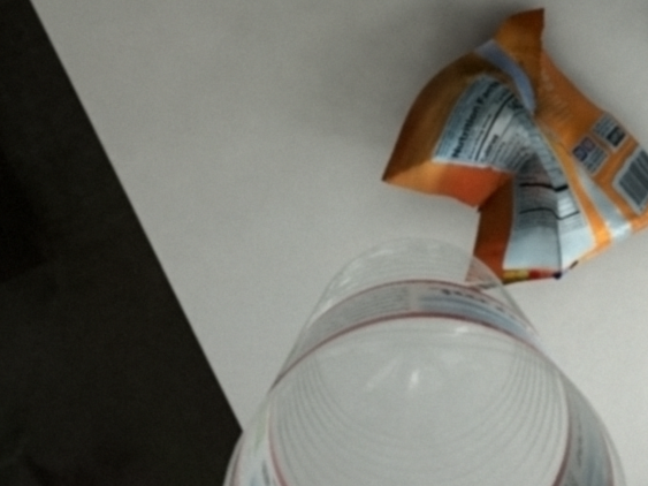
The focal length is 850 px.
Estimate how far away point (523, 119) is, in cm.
41.3
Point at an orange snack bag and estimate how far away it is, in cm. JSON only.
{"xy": [531, 164], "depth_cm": 43.0}
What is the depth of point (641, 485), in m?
0.521
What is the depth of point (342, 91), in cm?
46.9
